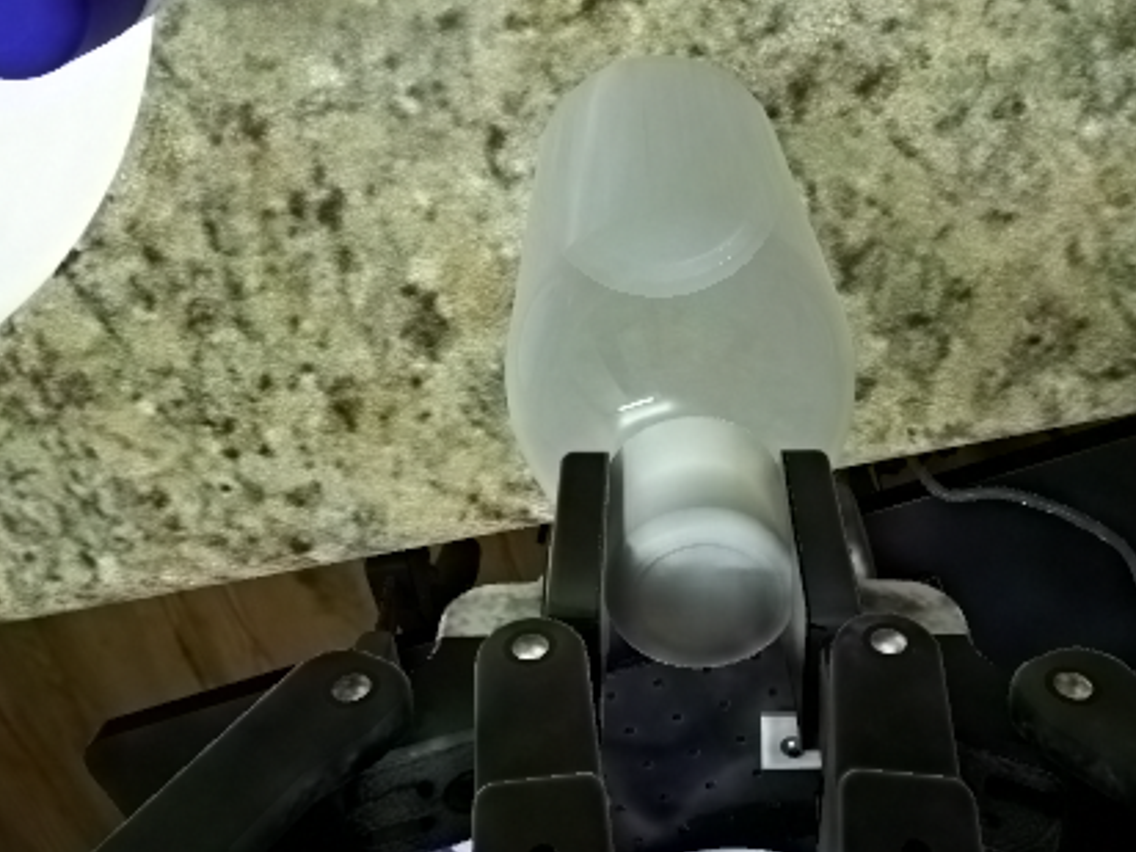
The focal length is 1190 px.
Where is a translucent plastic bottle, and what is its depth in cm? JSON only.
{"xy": [687, 299], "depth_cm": 17.7}
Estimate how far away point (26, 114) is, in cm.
46.8
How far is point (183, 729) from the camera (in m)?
0.632
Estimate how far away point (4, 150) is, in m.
0.471
